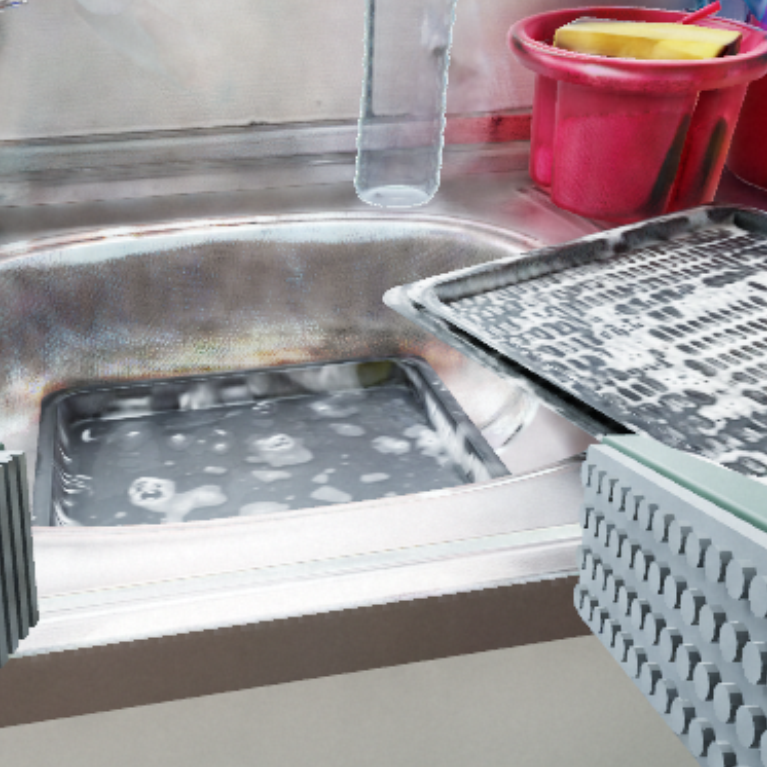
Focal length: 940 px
the point at (369, 508) distance (gripper tips): 28 cm
the point at (274, 698) relative offset (hand frame): 2 cm left, 15 cm down, 27 cm forward
the point at (595, 315) lateral side vs the fingertips: Right
